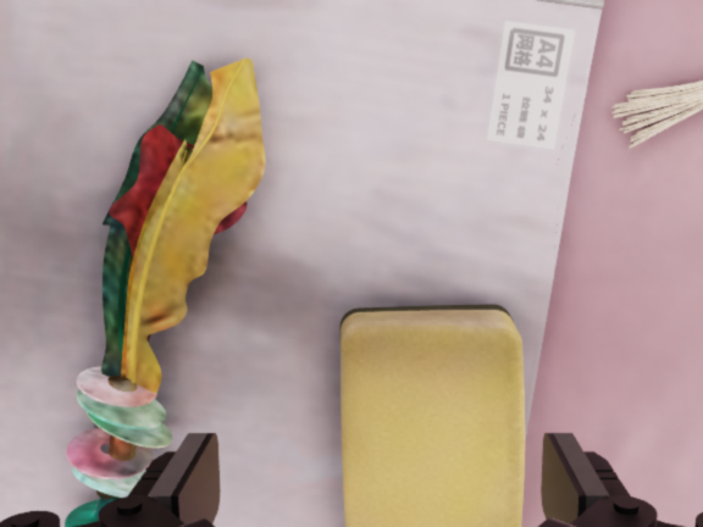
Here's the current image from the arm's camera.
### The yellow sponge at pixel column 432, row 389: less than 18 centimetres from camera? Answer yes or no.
no

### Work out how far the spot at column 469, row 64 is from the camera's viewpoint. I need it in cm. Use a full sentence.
Along the camera's viewing axis, the spot at column 469, row 64 is 29.3 centimetres out.

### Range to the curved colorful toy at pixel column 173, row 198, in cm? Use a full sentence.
The camera's distance to the curved colorful toy at pixel column 173, row 198 comes out to 28.0 centimetres.

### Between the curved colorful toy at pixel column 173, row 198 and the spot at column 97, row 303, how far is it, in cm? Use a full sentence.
The straight-line distance between the spot at column 97, row 303 and the curved colorful toy at pixel column 173, row 198 is 7.1 centimetres.

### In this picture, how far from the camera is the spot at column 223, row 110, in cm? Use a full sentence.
The spot at column 223, row 110 sits 27.8 centimetres from the camera.

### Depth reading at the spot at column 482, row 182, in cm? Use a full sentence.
Measured from the camera, the spot at column 482, row 182 is 30.3 centimetres away.

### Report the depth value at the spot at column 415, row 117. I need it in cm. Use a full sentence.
Along the camera's viewing axis, the spot at column 415, row 117 is 30.0 centimetres out.

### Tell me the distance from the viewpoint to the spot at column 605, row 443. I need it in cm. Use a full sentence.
The spot at column 605, row 443 is at a depth of 32.6 centimetres.

